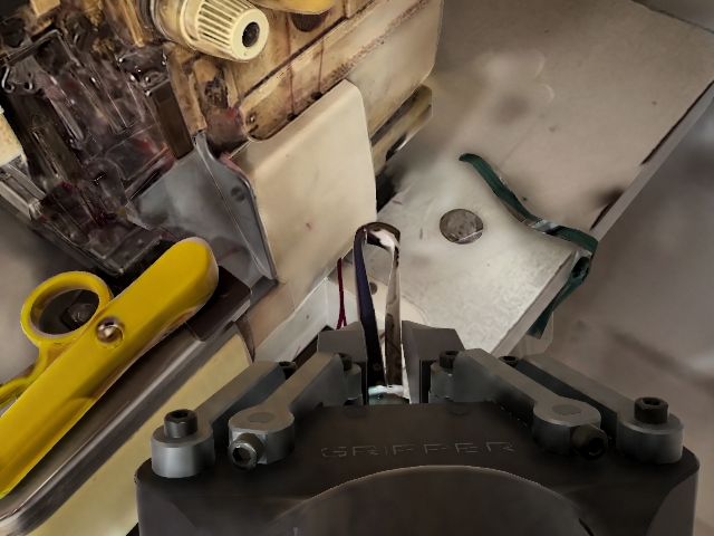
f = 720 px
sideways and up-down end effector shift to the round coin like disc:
right 5 centimeters, up 2 centimeters
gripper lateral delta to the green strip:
right 11 centimeters
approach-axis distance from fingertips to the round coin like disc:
14 centimeters
